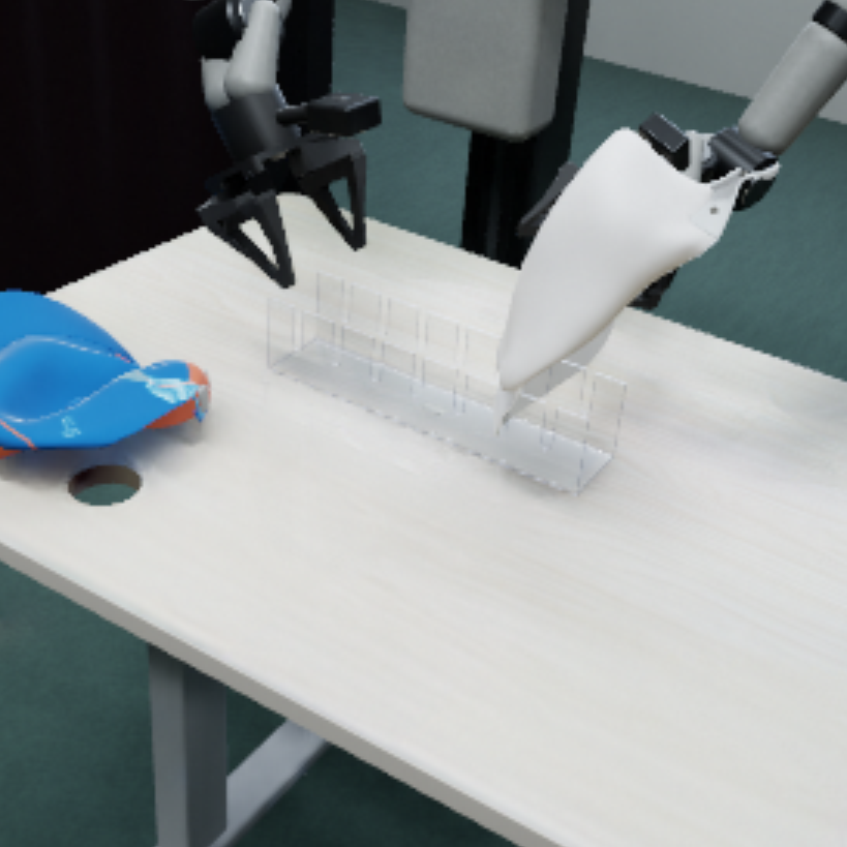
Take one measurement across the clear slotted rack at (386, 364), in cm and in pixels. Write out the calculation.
True span ≈ 30.4 cm
Opposite edges: (267, 305), (616, 445)
Span in the image = √((616 - 267)² + (445 - 305)²) = 376 px
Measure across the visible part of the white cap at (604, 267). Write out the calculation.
True span ≈ 8.0 cm
Opposite edges: (549, 212), (634, 297)
Span in the image = √((634 - 549)² + (297 - 212)²) = 120 px
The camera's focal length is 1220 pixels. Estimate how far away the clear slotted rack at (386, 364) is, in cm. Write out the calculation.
Distance = focal length × true span / span in the image = 1220 × 30.4 / 376 = 98.6 cm
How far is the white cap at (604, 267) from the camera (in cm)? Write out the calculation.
Distance = focal length × true span / span in the image = 1220 × 8.0 / 120 = 81.3 cm
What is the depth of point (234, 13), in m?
0.945
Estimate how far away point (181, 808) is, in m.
1.329
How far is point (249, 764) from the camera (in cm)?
151.3
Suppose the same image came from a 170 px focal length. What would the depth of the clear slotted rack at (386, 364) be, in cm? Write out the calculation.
Distance = focal length × true span / span in the image = 170 × 30.4 / 376 = 13.7 cm
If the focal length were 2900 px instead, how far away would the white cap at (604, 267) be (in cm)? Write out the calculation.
Distance = focal length × true span / span in the image = 2900 × 8.0 / 120 = 193.3 cm
